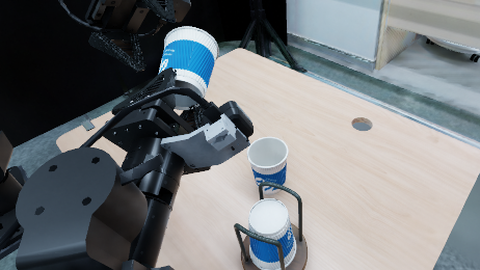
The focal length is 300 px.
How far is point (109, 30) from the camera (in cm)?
43.6
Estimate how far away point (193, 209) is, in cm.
56.3
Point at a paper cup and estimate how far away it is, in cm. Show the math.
Location: (183, 44)
Edges: (164, 50), (213, 67)
Apparent size = √((213 − 164)² + (67 − 50)²) = 52 px
Actual size ≈ 6.5 cm
Depth = focal length × actual size ÷ apparent size = 300 × 6.5 ÷ 52 = 37.5 cm
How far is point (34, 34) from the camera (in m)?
1.500
